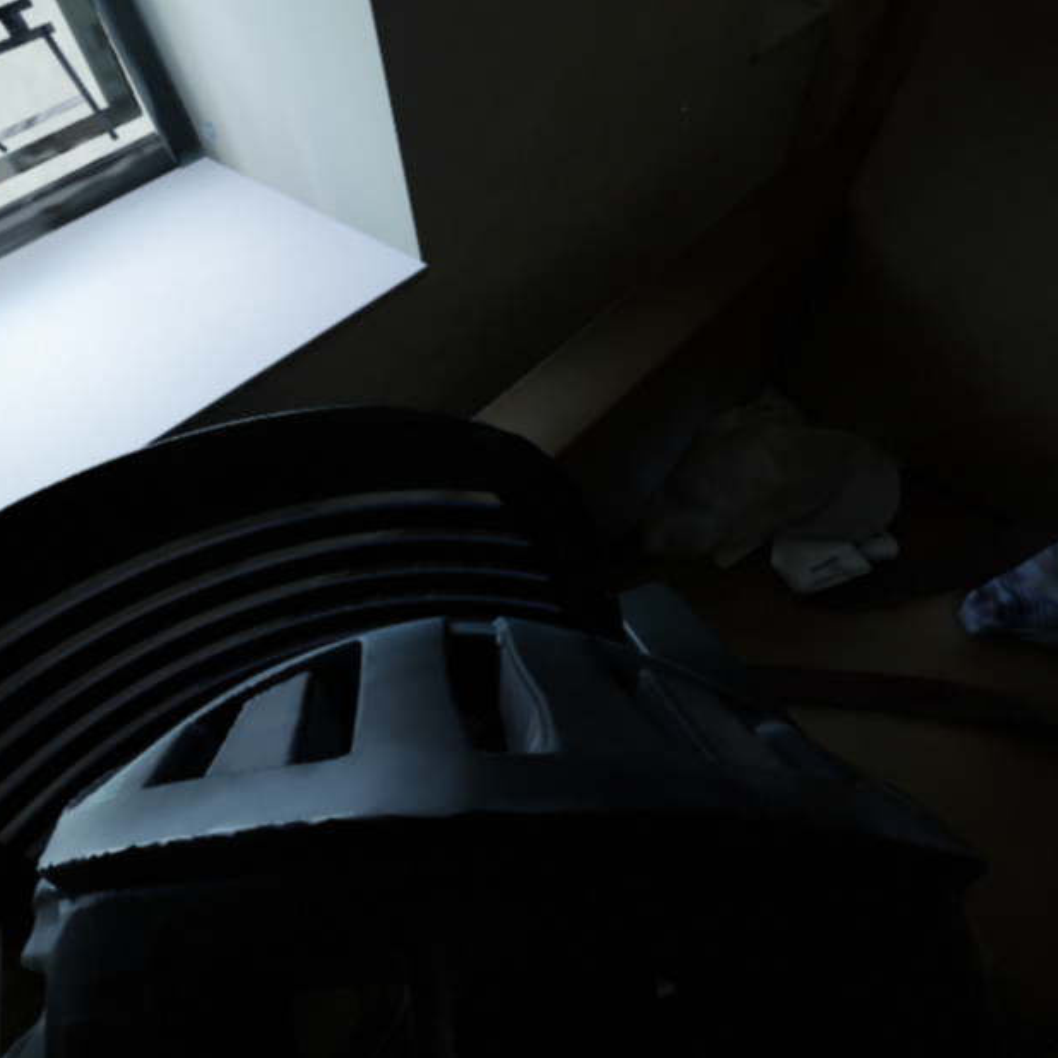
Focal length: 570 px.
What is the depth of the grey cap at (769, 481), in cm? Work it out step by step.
Actual size ≈ 28.3 cm
Endpoints: (650, 494), (896, 468)
Apparent size = √((896 − 650)² + (494 − 468)²) = 247 px
Depth = focal length × actual size / apparent size = 570 × 28.3 / 247 = 65.3 cm
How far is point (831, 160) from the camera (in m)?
0.685
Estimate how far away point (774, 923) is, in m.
0.071
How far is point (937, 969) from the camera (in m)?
0.077
